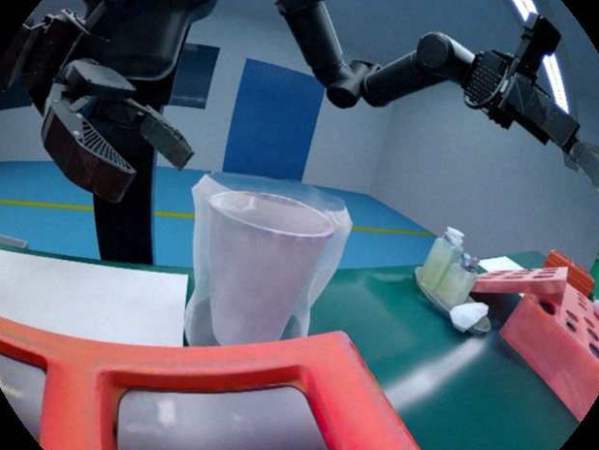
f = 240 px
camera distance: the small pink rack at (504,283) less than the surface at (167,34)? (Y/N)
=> N
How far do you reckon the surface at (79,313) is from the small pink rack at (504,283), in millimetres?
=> 638 mm
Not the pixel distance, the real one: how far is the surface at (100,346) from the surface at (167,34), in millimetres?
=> 378 mm
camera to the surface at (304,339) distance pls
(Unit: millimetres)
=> 103 mm
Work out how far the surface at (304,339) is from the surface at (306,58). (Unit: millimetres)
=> 520 mm
